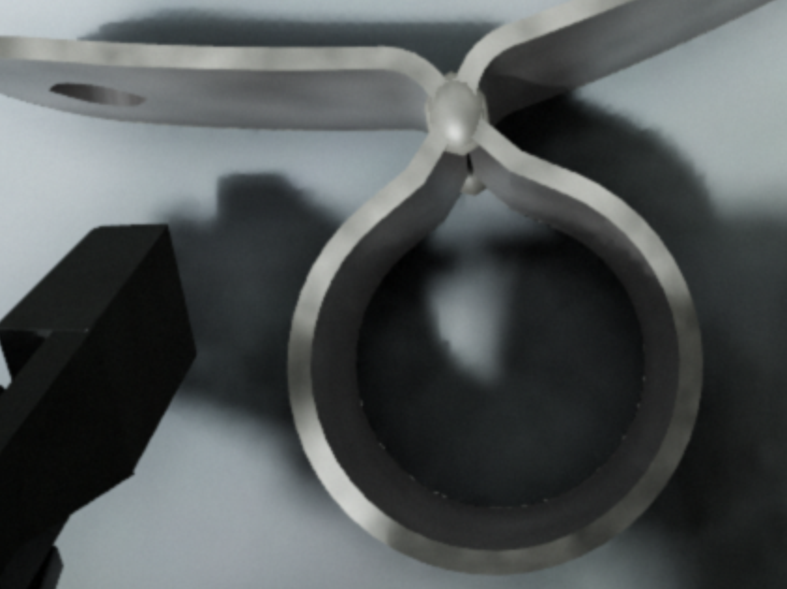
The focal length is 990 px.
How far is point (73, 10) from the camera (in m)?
0.117
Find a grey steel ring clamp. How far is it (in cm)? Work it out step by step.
Pixel: (643, 460)
Opposite edges: (445, 74), (535, 570)
Size in the image = sqrt((535 - 445)^2 + (570 - 74)^2) = 504 px
Physical size ≈ 4.5 cm
Depth = focal length * physical size / size in the image = 990 * 4.5 / 504 = 8.8 cm
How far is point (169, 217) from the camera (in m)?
0.114
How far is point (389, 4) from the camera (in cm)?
11.7
